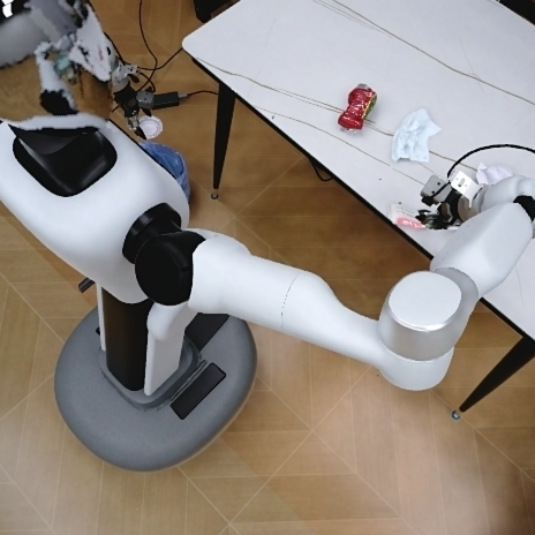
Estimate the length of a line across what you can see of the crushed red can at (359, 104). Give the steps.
Real size ≈ 12.2 cm
Opposite edges: (348, 131), (367, 86)
Size in the image = √((367 − 348)² + (131 − 86)²) = 49 px
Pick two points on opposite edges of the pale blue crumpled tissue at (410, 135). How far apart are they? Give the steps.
Real size ≈ 8.3 cm
Opposite edges: (396, 130), (427, 142)
Size in the image = √((427 − 396)² + (142 − 130)²) = 33 px
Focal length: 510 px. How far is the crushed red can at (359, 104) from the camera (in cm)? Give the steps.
Distance from the camera = focal length × real size / size in the image = 510 × 12.2 / 49 = 127.0 cm
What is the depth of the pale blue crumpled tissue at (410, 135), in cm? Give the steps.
Distance from the camera = focal length × real size / size in the image = 510 × 8.3 / 33 = 128.3 cm
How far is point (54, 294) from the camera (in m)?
1.88
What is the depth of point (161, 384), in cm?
141.9
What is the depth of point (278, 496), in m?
1.65
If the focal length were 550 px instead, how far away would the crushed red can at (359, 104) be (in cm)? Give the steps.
Distance from the camera = focal length × real size / size in the image = 550 × 12.2 / 49 = 136.9 cm
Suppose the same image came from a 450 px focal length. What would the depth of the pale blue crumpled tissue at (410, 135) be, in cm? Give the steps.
Distance from the camera = focal length × real size / size in the image = 450 × 8.3 / 33 = 113.2 cm
